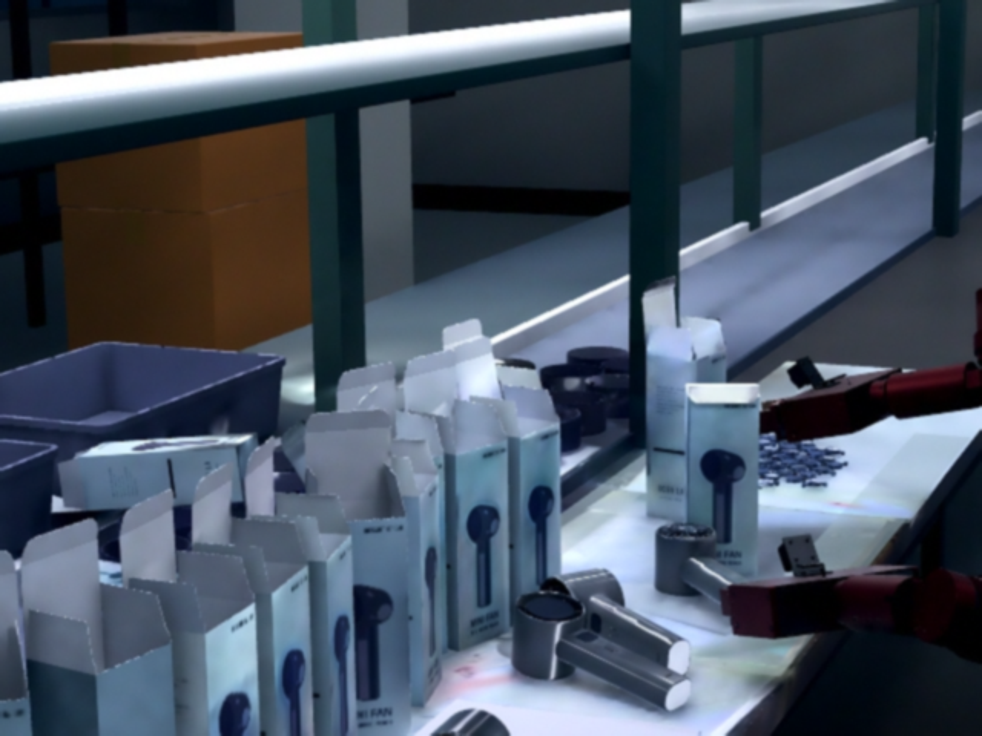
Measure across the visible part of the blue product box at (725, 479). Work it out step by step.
Real size ~ 7.1 cm
Opposite edges: (684, 479), (757, 479)
Size in the image = 757 - 684 = 73 px
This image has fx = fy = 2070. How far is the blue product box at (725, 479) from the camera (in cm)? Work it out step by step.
Distance from the camera = focal length * real size / size in the image = 2070 * 7.1 / 73 = 201.3 cm
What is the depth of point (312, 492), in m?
1.606
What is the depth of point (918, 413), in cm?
205.6
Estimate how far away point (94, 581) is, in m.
1.340
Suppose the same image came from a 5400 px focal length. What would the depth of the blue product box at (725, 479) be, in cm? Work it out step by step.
Distance from the camera = focal length * real size / size in the image = 5400 * 7.1 / 73 = 525.2 cm
